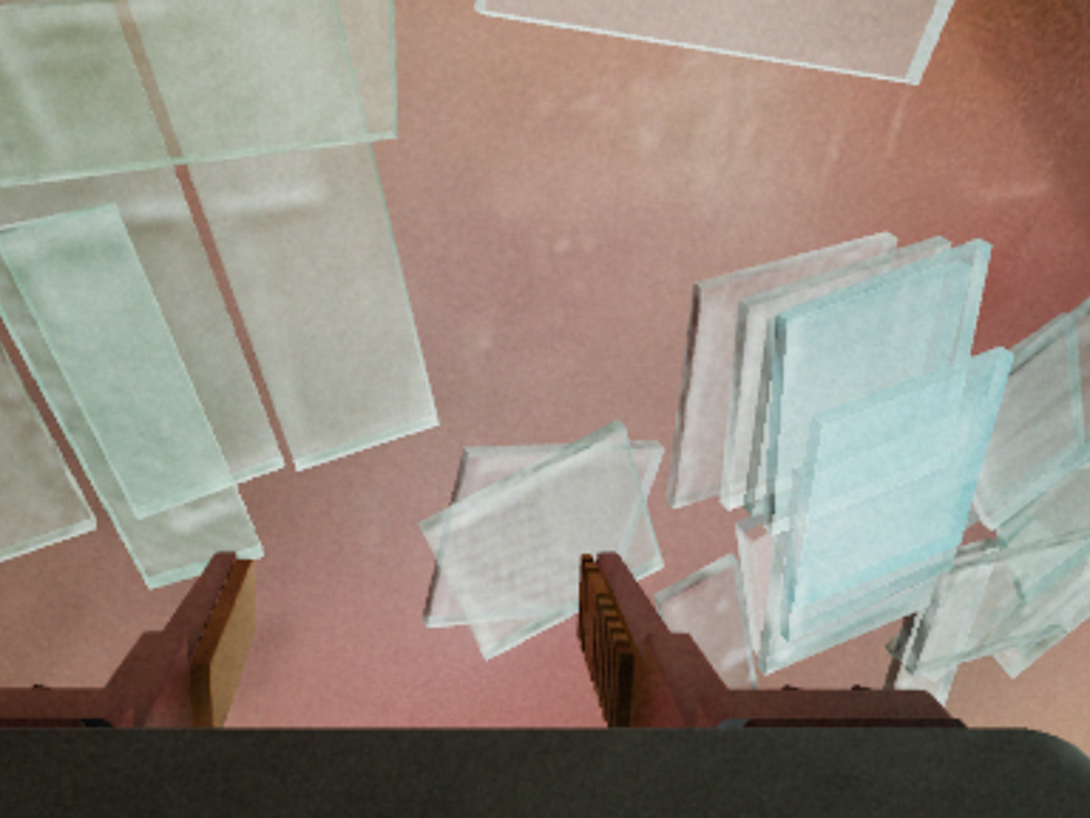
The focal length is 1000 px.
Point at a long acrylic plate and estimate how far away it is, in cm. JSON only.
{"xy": [160, 484], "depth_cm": 18.9}
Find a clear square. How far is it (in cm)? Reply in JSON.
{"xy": [515, 552], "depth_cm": 22.9}
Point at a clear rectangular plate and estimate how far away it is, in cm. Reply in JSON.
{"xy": [705, 362], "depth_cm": 22.1}
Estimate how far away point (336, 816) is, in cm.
8.4
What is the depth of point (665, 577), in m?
0.263
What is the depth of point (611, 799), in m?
0.087
